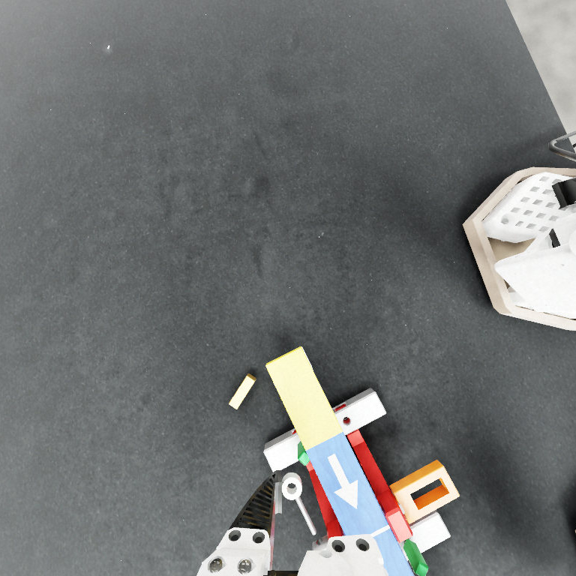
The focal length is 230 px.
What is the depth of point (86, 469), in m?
0.18
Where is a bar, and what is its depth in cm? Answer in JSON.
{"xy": [356, 406], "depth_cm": 17.4}
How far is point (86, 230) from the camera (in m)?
0.21
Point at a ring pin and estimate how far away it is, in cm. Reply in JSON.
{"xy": [286, 492], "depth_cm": 14.4}
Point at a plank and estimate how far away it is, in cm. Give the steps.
Pixel: (296, 382)
Edge pixels: (318, 479), (357, 460)
Size in the image = √((357 − 318)² + (479 − 460)²) = 43 px
True size ≈ 2.6 cm
Depth = focal length × true size / size in the image = 230 × 2.6 / 43 = 13.9 cm
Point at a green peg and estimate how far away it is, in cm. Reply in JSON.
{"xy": [417, 558], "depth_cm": 15.0}
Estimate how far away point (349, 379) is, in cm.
18.7
